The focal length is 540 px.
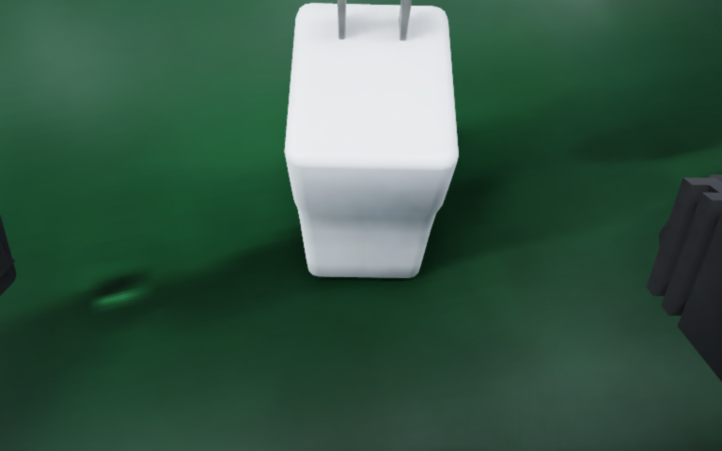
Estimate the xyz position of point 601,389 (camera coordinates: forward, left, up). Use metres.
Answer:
(0.145, -0.064, -0.044)

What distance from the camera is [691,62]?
19.4 cm

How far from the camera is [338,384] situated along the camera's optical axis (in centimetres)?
14.4

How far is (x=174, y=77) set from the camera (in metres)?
0.186

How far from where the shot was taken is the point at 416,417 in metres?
0.141

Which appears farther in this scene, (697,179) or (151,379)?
(151,379)

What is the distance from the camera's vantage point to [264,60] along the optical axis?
0.190 meters

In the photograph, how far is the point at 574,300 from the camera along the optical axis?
155 millimetres

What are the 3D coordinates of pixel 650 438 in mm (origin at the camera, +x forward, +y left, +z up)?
(140, -75, -55)

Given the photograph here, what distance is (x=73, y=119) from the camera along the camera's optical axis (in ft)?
0.584

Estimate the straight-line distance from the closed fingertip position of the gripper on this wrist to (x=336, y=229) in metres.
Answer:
0.063

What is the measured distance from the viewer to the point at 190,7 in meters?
0.200

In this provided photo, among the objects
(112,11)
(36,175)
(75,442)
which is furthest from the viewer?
(112,11)

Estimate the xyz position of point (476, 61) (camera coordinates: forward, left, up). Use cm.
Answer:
(19.2, -4.1, 5.8)

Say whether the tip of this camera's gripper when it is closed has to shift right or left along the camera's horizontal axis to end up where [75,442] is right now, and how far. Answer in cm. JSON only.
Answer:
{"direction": "left", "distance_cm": 6.9}

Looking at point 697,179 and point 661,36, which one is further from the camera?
point 661,36

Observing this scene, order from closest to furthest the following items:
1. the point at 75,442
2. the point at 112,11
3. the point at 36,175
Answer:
the point at 75,442 < the point at 36,175 < the point at 112,11

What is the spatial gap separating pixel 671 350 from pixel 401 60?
0.111 m

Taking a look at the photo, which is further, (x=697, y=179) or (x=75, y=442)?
(x=75, y=442)

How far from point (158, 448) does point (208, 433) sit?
0.041ft

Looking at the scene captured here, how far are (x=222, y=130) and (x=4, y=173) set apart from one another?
0.068 meters

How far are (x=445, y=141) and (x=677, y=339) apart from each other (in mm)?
100

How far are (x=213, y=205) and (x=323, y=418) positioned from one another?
7.1cm

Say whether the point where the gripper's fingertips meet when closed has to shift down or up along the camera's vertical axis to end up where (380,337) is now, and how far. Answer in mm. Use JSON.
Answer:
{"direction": "down", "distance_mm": 30}

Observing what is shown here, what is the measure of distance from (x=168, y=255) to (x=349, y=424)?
71 mm

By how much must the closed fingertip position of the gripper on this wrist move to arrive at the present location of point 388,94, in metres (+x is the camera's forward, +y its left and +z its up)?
(0.038, -0.008, 0.026)

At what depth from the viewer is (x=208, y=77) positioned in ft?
0.613
